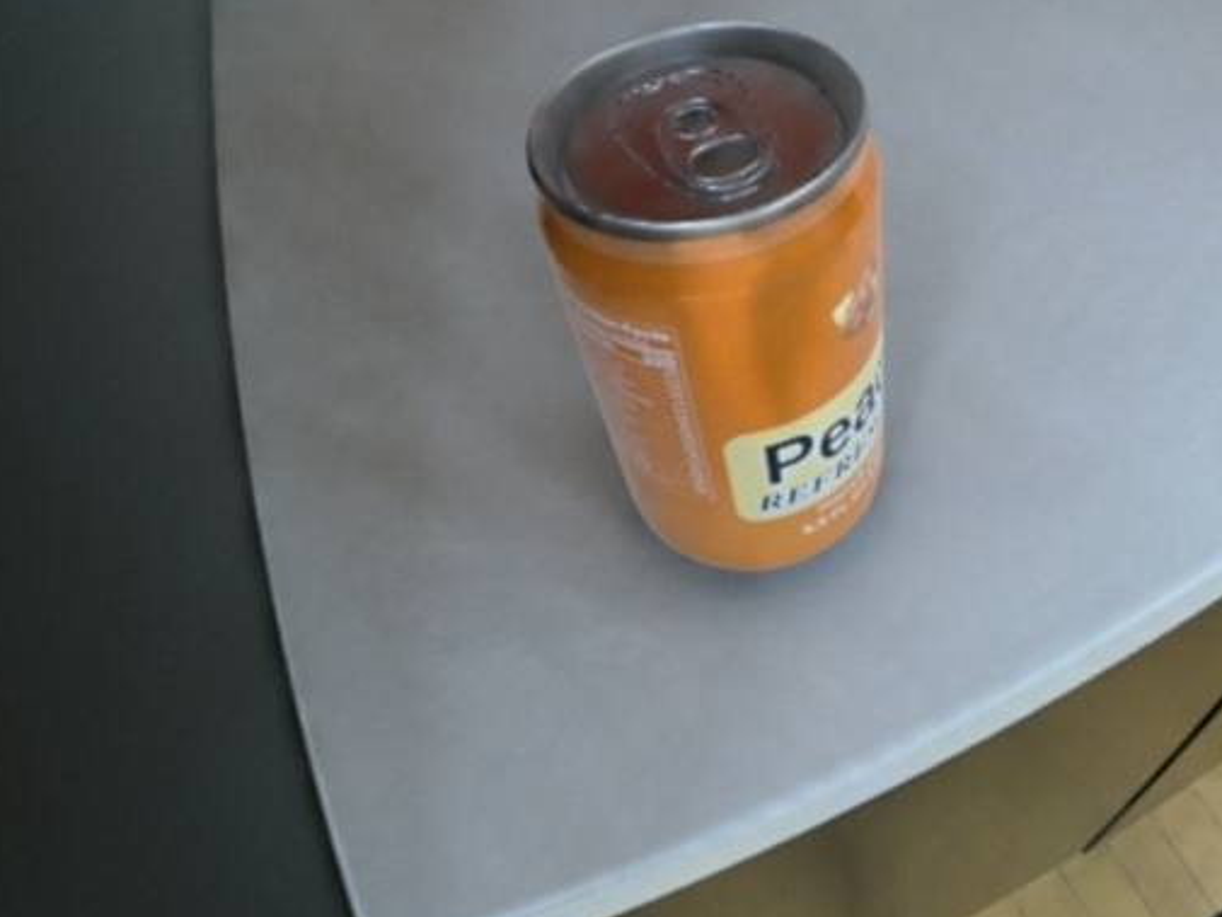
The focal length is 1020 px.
need width of the orange can
Don't use digits.
Answer: Five centimetres
How long do you think the orange can is? Don't use digits.
Answer: Eleven centimetres
Work out how far the orange can is from the camera's viewpoint. Don't use digits.
Answer: Fourteen centimetres
